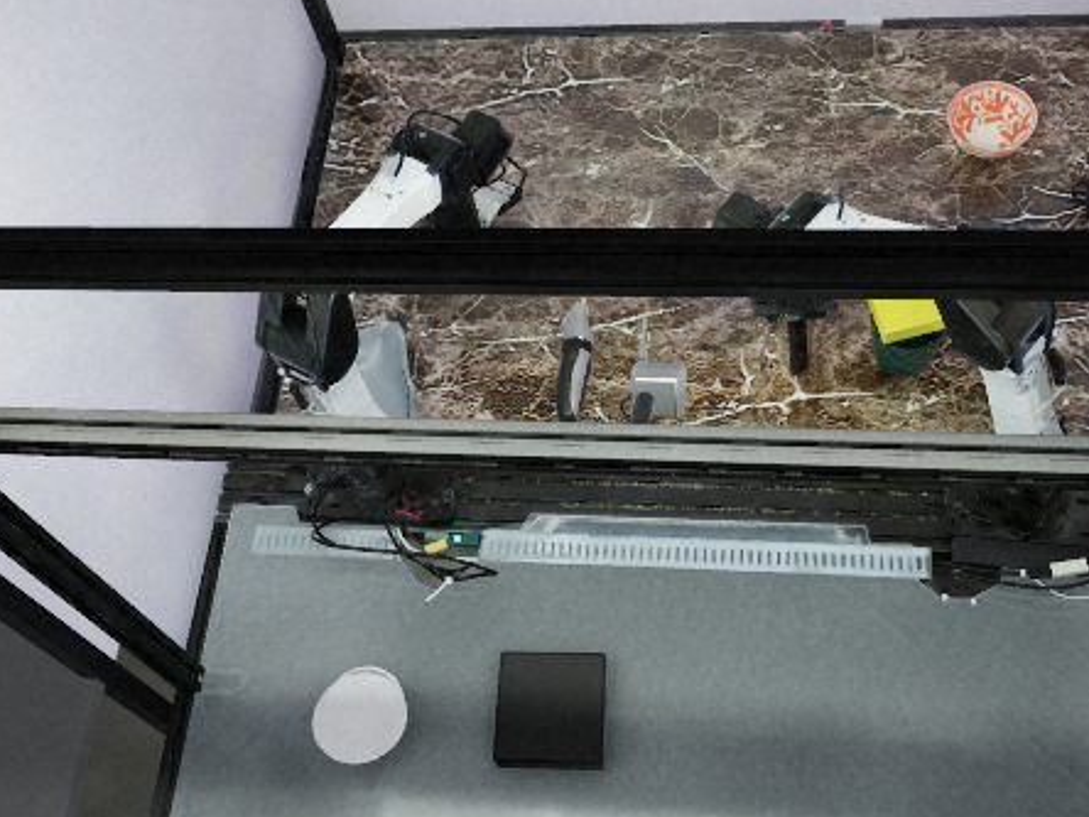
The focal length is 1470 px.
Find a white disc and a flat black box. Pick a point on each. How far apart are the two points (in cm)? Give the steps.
White disc: pixel (378, 712), depth ≈ 169.2 cm
Flat black box: pixel (570, 722), depth ≈ 167.3 cm
Gap in the image plane ≈ 21.9 cm
Depth gap = 169.2 − 167.3 = 1.9 cm
Straight-line distance = √(gap in the image plane² + depth gap²) = √(21.9² + 1.9²) = 22.0 cm
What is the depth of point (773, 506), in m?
1.798
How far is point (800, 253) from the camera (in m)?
0.836
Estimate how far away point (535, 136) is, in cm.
211.0
